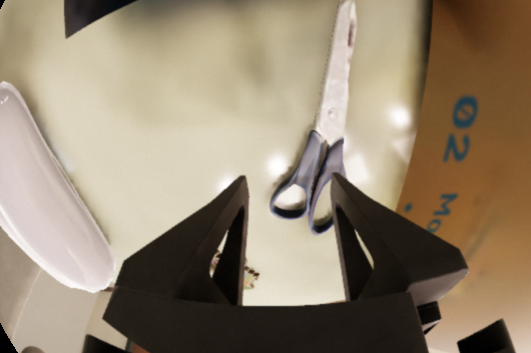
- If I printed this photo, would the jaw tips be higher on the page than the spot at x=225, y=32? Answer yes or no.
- no
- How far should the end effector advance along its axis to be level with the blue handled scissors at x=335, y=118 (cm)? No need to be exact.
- 4 cm
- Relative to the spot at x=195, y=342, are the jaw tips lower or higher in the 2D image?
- higher
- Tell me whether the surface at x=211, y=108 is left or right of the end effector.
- left
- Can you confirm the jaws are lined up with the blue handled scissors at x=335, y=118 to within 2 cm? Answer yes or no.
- no
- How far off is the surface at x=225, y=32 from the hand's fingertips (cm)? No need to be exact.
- 9 cm
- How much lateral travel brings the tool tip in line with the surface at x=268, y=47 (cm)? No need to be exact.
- left 1 cm
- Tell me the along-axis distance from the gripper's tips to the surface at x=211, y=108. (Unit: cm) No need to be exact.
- 5 cm
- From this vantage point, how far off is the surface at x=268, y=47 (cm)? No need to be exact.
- 12 cm
